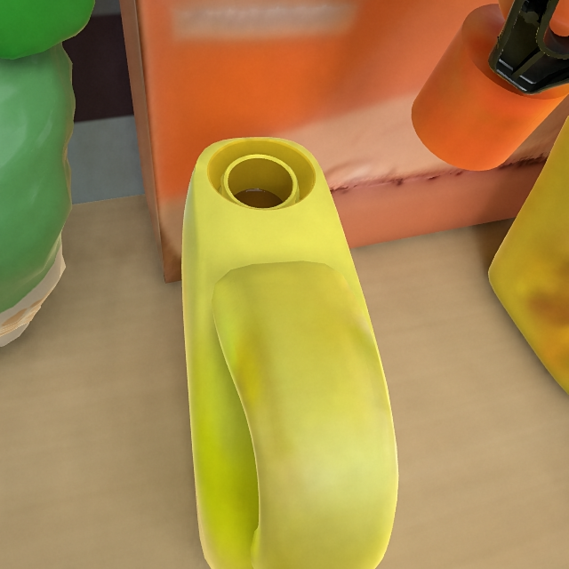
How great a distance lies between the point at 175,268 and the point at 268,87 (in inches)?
5.98

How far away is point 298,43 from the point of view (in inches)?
10.35

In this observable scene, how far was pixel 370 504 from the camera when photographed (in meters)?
0.130

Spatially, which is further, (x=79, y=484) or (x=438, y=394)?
(x=438, y=394)

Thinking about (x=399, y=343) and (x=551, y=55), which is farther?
(x=399, y=343)

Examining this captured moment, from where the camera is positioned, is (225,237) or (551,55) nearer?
(551,55)

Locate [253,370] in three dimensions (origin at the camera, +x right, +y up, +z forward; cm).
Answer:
(-0.7, -2.0, 13.9)

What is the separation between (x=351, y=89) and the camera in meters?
0.297

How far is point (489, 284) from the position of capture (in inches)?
17.21

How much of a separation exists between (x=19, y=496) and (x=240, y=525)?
0.709 ft

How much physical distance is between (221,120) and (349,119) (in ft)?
0.231

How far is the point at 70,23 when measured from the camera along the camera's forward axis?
0.210 metres

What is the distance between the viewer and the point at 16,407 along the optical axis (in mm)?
351

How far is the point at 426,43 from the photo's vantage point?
0.934ft

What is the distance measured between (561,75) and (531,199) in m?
0.257

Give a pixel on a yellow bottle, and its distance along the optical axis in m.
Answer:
(260, 220), 0.195 m

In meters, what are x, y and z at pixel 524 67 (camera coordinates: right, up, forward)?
(0.055, 0.050, 0.137)

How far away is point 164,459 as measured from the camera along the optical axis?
345mm
